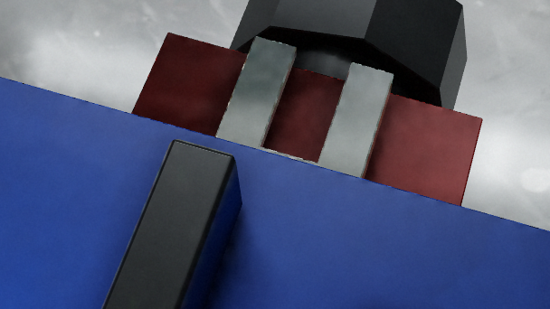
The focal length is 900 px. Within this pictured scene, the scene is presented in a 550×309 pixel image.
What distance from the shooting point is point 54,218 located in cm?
14.3

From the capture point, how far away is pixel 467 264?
0.138m

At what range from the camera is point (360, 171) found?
163 millimetres

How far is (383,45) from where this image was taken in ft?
0.631

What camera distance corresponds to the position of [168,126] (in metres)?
0.150

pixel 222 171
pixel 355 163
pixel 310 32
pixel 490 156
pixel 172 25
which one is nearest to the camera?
pixel 222 171

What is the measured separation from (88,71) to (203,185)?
18.7 cm

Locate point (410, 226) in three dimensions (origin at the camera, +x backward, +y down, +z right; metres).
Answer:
(-0.141, 0.011, 0.021)

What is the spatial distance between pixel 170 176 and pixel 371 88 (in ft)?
0.184

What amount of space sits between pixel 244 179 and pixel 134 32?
0.175 meters

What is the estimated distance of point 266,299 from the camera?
13.7cm

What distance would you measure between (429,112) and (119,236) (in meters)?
0.067

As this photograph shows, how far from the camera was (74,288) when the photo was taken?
13.9 centimetres

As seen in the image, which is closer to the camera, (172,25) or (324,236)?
(324,236)

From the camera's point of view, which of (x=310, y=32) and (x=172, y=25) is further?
(x=172, y=25)

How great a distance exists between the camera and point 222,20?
31.1cm

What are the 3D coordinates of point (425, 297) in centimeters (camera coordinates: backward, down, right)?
(-13.6, 2.2, 2.3)

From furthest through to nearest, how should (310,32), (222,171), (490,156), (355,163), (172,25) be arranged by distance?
(172,25)
(490,156)
(310,32)
(355,163)
(222,171)

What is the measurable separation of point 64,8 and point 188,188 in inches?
8.04

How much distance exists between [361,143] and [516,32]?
162 mm

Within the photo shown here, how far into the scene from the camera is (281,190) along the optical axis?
0.144m

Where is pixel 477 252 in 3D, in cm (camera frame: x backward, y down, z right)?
(-13.9, 1.5, 3.2)

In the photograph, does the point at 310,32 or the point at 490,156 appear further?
the point at 490,156
